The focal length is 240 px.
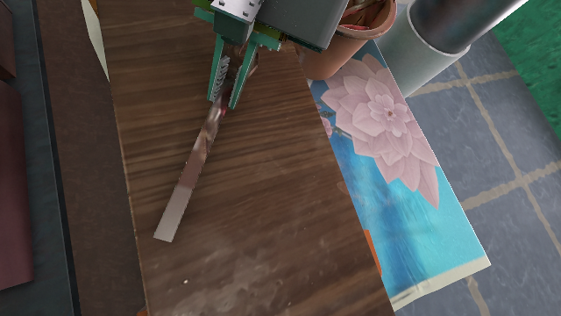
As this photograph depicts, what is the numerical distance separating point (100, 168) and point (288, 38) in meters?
0.309

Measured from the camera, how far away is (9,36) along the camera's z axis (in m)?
0.356

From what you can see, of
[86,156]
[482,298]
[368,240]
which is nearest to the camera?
[368,240]

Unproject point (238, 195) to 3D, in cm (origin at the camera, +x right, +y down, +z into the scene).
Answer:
(-4.2, 3.7, 24.1)

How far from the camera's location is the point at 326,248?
246mm

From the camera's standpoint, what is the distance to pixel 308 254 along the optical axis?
0.240 meters

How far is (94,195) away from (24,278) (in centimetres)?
10.9

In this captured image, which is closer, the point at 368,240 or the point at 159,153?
the point at 159,153

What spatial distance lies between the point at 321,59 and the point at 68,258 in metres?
0.459

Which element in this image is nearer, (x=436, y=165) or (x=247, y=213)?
(x=247, y=213)

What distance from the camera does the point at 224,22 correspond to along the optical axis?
159mm

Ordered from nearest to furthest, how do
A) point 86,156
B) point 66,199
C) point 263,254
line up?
point 263,254
point 66,199
point 86,156

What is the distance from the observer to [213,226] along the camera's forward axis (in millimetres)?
226

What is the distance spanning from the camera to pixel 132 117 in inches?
9.36

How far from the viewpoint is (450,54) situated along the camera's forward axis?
540 mm

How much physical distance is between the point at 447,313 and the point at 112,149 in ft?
5.343

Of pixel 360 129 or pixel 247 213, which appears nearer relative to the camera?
pixel 247 213

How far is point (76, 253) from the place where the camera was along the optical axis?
300mm

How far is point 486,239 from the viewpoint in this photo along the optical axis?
4.726ft

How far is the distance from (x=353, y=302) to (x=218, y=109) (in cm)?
22.8

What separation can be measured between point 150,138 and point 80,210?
179 millimetres

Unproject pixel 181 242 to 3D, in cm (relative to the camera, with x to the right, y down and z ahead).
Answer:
(-8.8, 7.6, 21.6)

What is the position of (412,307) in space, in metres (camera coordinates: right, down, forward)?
(0.657, 0.744, 1.200)
